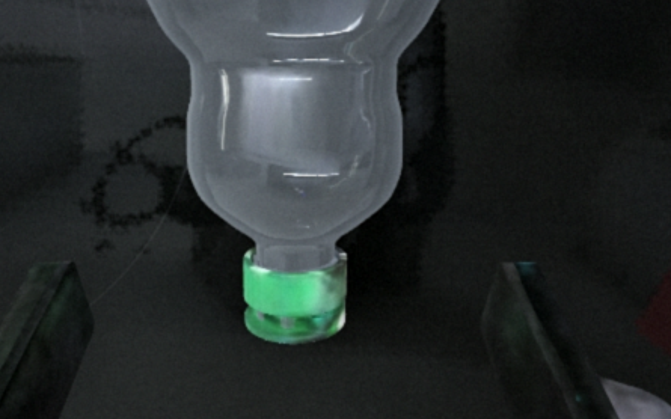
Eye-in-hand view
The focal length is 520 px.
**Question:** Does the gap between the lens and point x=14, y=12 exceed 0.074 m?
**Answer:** yes

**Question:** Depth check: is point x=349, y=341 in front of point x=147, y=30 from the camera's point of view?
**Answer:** no

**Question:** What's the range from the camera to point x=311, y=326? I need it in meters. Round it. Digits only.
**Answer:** 0.14

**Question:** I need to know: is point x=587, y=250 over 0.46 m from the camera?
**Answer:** no

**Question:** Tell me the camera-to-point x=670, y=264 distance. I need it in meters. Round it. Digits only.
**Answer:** 0.19

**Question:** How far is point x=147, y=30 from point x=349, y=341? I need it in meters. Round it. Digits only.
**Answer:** 0.13

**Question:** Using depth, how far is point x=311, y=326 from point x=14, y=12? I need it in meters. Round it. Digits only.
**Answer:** 0.13

